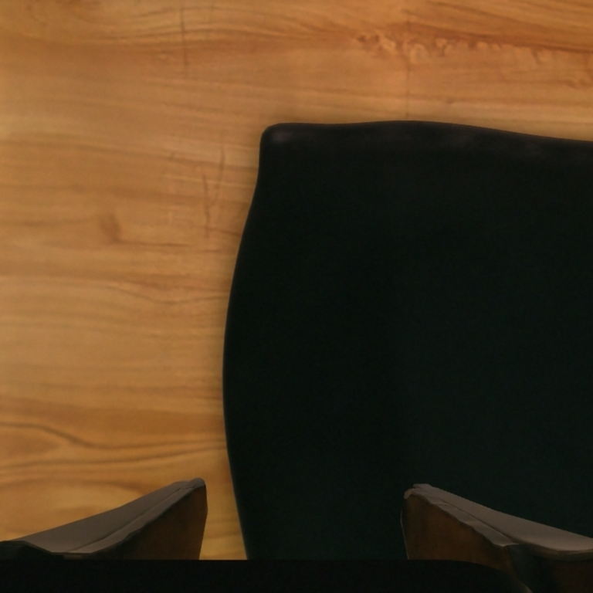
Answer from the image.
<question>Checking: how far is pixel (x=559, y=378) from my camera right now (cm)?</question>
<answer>about 17.2cm</answer>
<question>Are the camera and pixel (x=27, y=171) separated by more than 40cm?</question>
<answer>nope</answer>
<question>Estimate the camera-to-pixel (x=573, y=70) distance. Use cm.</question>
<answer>about 18.4cm</answer>
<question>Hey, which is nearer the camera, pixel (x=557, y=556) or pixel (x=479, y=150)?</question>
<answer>pixel (x=557, y=556)</answer>
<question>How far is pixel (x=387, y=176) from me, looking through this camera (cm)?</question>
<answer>about 16.9cm</answer>
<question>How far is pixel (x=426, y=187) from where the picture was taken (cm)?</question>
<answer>about 17.0cm</answer>
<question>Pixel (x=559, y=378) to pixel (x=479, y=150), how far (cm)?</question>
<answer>about 7.5cm</answer>
